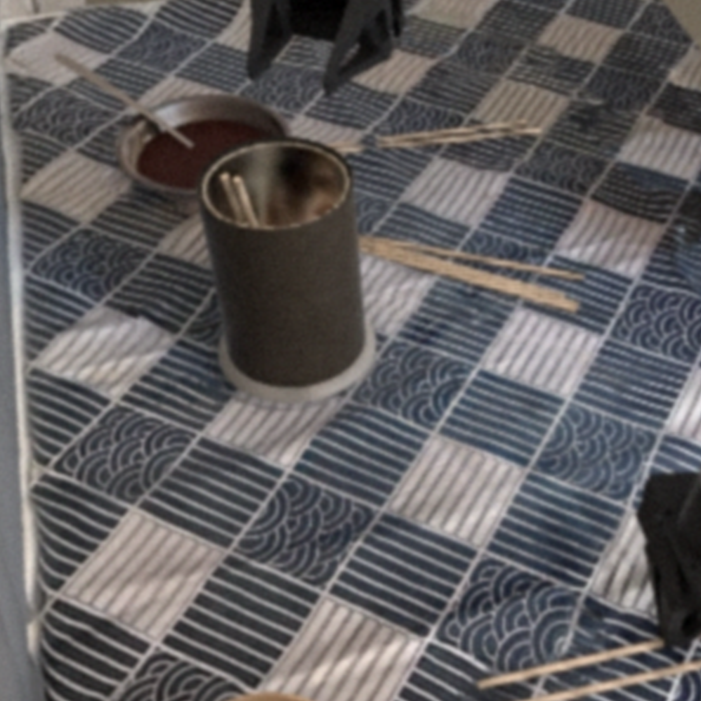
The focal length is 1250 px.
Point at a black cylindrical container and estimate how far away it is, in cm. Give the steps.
Pixel: (312, 253)
Opposite edges: (268, 137), (304, 403)
Span in pixels = sqrt((304 - 268)^2 + (403 - 137)^2) = 268 px
Actual span: about 19.9 cm
Depth = focal length * actual span / span in pixels = 1250 * 19.9 / 268 = 92.8 cm
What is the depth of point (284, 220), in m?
0.959
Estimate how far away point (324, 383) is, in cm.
94.2
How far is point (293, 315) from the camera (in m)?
0.889
